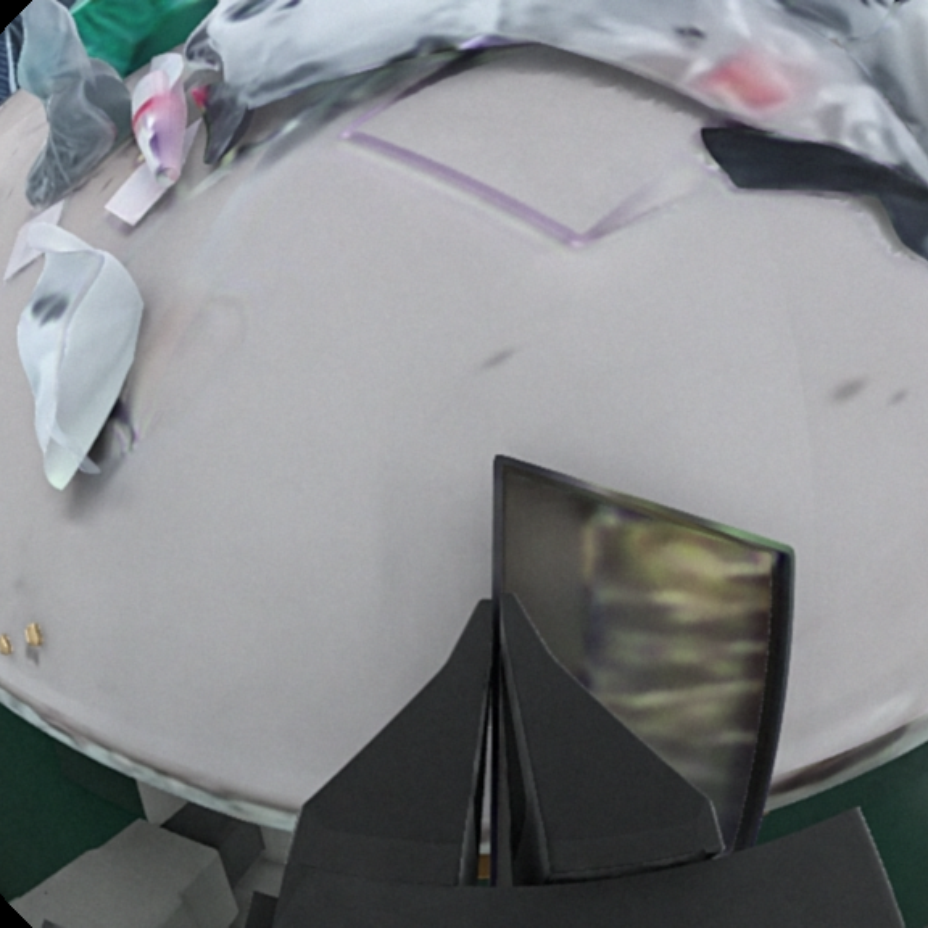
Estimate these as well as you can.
Sideways adjustment for the crumpled white rag? (Unit: mm)
Left: 177 millimetres

How far must I push the gripper forward so the fingertips line up with the crumpled white rag? (Unit: mm)
55 millimetres

